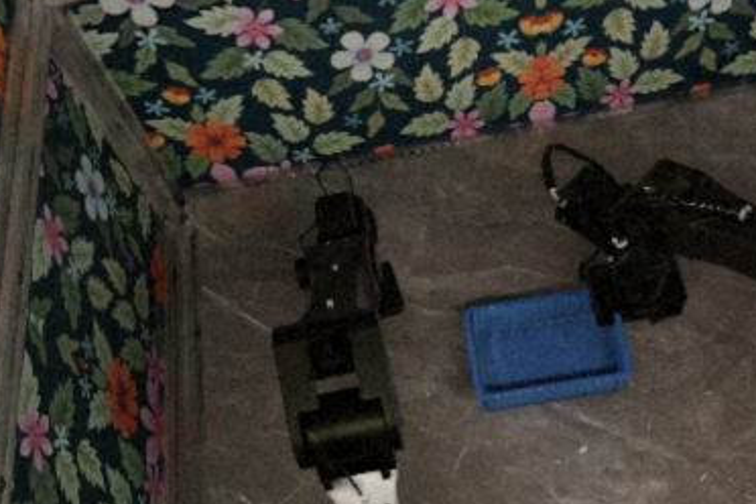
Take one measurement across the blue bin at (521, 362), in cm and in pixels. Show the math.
Physical span ≈ 19.9 cm
Edge pixels: (469, 361), (625, 335)
Span in the image = √((625 − 469)² + (361 − 335)²) = 158 px
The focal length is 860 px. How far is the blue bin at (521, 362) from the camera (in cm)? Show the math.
Distance = focal length × physical span ÷ span in the image = 860 × 19.9 ÷ 158 = 108.3 cm
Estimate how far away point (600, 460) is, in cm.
107.3
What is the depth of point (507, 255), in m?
1.226
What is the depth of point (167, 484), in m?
1.157
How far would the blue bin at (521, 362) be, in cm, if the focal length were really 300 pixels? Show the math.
Distance = focal length × physical span ÷ span in the image = 300 × 19.9 ÷ 158 = 37.8 cm
